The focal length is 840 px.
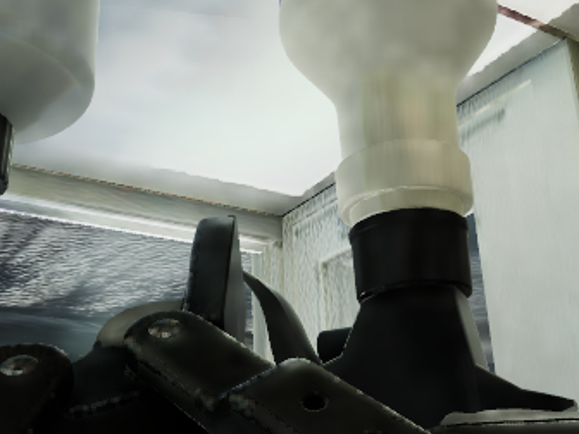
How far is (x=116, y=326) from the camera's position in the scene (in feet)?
0.418

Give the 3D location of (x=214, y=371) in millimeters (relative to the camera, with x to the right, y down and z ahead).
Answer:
(-9, 19, 103)

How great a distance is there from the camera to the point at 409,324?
213 millimetres

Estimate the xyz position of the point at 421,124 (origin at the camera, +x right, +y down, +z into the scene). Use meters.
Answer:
(0.036, -0.025, 0.228)

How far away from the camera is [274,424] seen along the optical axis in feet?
0.288

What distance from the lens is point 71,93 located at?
18.3 centimetres

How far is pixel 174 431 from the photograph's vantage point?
0.375 feet

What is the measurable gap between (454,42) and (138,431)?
16.3 centimetres

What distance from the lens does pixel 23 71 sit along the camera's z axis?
0.170m

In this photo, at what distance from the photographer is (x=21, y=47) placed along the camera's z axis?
0.166 m

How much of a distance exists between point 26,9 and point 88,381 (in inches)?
3.33

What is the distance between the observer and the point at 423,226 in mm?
218

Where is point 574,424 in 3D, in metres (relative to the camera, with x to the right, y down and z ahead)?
(0.033, 0.024, 0.096)

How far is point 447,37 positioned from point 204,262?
0.129m

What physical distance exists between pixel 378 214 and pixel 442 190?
0.061 feet

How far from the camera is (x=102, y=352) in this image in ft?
0.394
